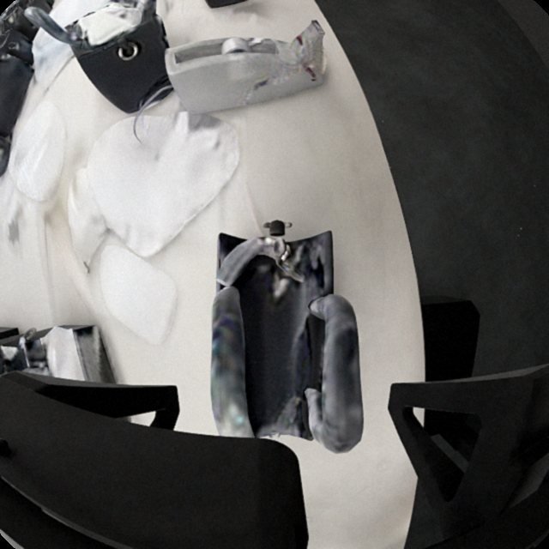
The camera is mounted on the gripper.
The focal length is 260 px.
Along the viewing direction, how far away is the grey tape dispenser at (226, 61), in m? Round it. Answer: The grey tape dispenser at (226, 61) sits about 0.24 m away.
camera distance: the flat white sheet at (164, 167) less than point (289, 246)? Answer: No.
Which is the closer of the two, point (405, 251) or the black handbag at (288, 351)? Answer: The black handbag at (288, 351) is closer to the camera.
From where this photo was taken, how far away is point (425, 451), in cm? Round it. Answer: Close to 7 cm.
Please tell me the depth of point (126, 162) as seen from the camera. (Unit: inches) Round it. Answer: 12 in or so.
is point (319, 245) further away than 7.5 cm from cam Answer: Yes.
